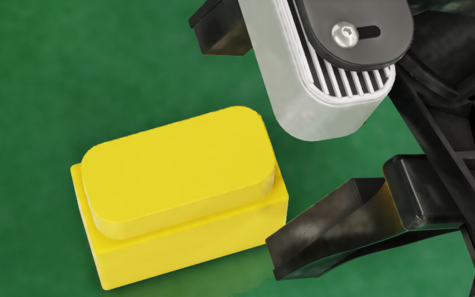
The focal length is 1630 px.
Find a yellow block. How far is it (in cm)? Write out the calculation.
Pixel: (177, 192)
Edge pixels: (83, 222), (278, 165)
Size in pixels = √((278 - 83)² + (222 - 165)²) = 203 px
True size ≈ 6.4 cm
Distance = focal length × true size / size in pixels = 1630 × 6.4 / 203 = 51.4 cm
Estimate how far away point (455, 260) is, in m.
0.55
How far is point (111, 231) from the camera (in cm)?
50.0
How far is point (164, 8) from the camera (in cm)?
58.1
